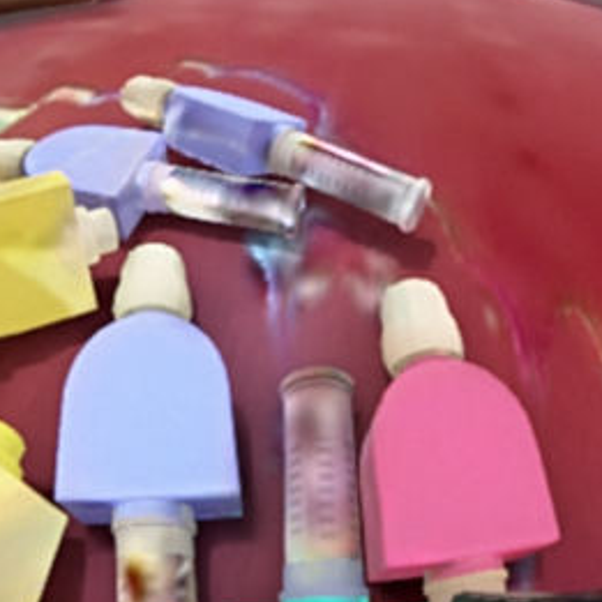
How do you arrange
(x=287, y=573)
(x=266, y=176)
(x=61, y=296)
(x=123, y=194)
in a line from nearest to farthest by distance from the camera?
(x=287, y=573) < (x=61, y=296) < (x=123, y=194) < (x=266, y=176)

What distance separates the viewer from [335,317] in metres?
0.198

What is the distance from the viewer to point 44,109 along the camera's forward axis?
29.1cm

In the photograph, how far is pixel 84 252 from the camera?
171mm

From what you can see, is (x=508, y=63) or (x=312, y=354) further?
(x=508, y=63)

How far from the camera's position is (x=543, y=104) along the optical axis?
1.067 ft

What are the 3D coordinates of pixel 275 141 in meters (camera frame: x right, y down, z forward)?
(-0.011, -0.069, 0.216)

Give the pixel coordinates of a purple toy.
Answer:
(114, 167)

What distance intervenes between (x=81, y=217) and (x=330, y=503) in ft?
0.419

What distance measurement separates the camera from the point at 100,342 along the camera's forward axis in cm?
15.2

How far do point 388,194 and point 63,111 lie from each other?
22.2cm

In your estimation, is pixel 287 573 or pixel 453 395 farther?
pixel 453 395

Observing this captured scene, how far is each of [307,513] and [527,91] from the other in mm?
341

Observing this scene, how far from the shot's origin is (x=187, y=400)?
0.143 metres

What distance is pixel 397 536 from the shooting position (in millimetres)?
121

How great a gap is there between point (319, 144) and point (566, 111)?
0.226 m

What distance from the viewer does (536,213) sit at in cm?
24.5

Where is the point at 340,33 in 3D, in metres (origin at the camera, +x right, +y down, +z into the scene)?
(0.036, -0.219, 0.382)
